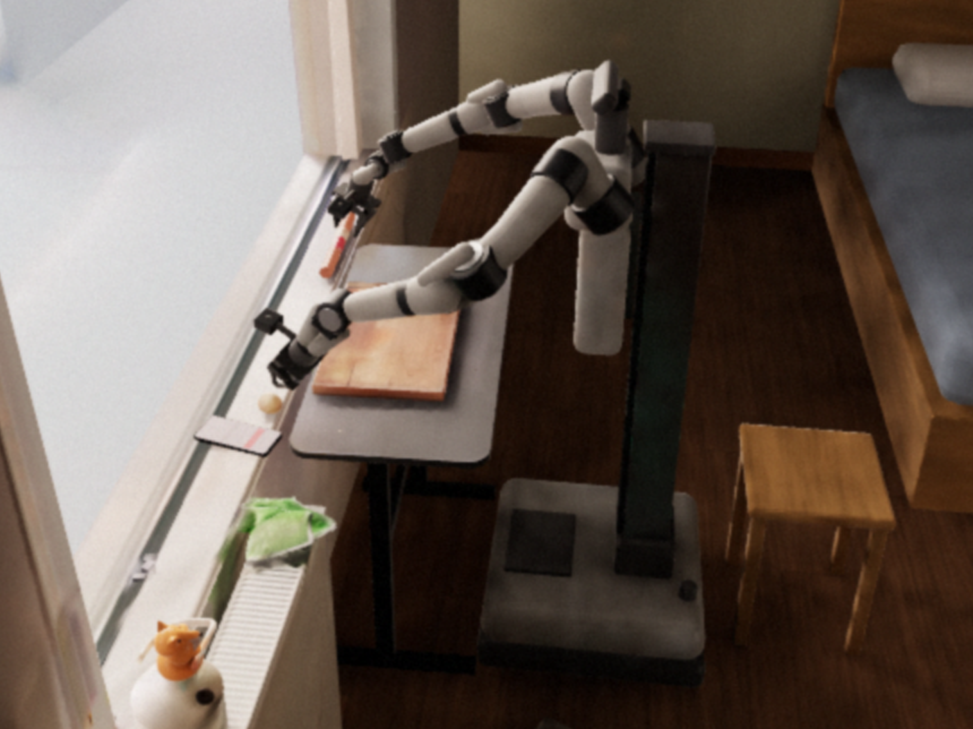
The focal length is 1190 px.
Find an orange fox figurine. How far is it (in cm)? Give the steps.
Position in the image: (169, 645)
Edges: (179, 625), (179, 680)
Size in the image = 680 − 625 = 55 px
Physical size ≈ 7.4 cm
Distance = focal length × physical size ÷ size in the image = 1190 × 7.4 ÷ 55 = 160.1 cm
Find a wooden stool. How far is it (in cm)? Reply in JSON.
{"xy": [846, 477], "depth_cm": 257.8}
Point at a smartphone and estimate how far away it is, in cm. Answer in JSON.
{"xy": [215, 432], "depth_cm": 224.3}
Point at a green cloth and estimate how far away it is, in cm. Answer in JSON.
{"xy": [307, 525], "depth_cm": 198.8}
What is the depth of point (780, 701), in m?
2.560
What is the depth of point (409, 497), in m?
3.121
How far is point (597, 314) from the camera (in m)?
2.287
